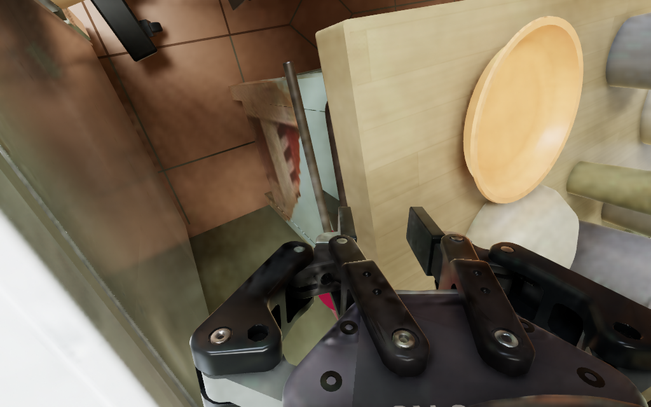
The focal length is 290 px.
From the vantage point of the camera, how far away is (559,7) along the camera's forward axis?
1.034 feet

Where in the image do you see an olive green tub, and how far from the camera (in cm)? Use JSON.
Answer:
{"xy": [627, 187], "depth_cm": 39.7}

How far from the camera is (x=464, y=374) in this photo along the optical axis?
70 millimetres

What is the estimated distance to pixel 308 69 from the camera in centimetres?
111.3

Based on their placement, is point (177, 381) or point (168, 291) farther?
point (168, 291)

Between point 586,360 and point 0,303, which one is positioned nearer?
point 586,360

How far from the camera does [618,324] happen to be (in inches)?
3.24

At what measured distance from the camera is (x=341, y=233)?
0.449 feet

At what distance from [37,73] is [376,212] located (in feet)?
1.143

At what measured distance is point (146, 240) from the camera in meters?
0.396

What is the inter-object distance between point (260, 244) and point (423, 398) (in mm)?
929

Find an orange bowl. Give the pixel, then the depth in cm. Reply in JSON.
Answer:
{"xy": [527, 95], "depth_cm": 32.9}

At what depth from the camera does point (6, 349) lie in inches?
6.64

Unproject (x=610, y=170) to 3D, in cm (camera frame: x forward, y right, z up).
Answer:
(41.8, 40.6, 4.8)

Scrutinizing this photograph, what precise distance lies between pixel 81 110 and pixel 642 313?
517 mm

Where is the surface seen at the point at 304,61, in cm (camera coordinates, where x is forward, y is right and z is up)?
(109.7, -7.7, 53.0)

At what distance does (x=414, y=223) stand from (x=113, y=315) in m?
0.220

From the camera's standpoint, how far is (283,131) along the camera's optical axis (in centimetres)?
64.8

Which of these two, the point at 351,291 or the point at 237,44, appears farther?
the point at 237,44
